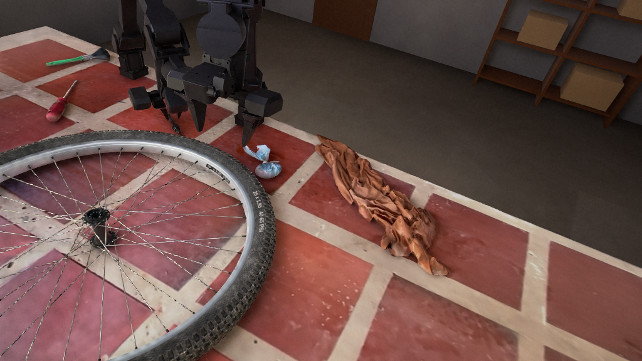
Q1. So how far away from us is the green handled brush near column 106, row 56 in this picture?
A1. 124.7 centimetres

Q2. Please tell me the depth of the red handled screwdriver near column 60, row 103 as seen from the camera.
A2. 100.0 centimetres

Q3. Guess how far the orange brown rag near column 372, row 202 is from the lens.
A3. 84.8 centimetres

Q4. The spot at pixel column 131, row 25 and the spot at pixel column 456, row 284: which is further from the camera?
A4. The spot at pixel column 131, row 25

